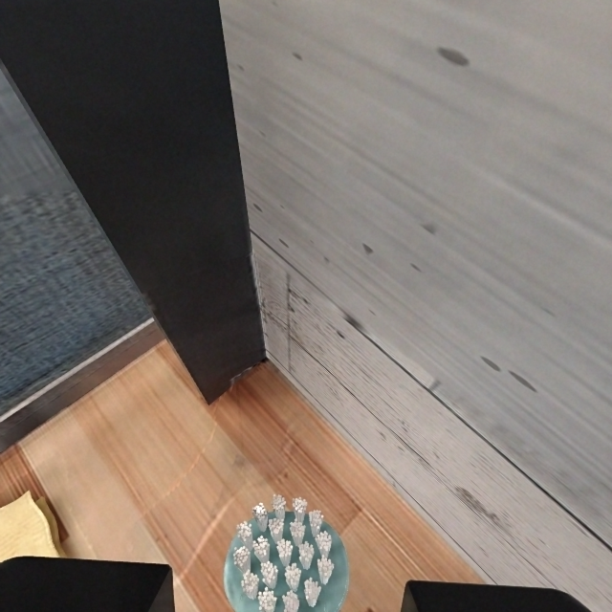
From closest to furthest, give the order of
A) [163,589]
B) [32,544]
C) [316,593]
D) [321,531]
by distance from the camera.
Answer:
[163,589] < [316,593] < [321,531] < [32,544]

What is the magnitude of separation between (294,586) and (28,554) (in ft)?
0.497

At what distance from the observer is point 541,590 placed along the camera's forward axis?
43 millimetres

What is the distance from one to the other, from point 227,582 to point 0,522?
0.462 ft

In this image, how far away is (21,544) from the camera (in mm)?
188

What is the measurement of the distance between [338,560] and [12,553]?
167mm

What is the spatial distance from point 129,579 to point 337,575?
0.355ft

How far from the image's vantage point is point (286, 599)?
11.1 centimetres

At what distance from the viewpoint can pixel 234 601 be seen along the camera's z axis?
0.121 metres

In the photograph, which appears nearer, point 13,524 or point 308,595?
point 308,595

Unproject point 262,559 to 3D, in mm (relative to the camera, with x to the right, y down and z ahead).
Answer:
(-14, 82, 125)

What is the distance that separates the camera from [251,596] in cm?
11.8

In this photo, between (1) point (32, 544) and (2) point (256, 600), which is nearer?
(2) point (256, 600)

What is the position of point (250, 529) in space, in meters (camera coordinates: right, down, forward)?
(-0.018, 0.073, 0.126)

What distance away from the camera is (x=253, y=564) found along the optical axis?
0.129 m

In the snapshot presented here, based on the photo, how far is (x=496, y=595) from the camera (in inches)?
1.64

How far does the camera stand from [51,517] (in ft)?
0.654
